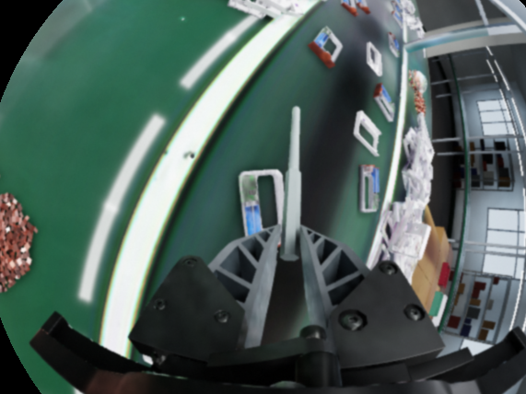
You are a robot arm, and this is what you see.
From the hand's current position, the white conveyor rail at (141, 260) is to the left.
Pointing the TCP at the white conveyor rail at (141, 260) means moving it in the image down.
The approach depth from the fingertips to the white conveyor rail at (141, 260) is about 42 mm.
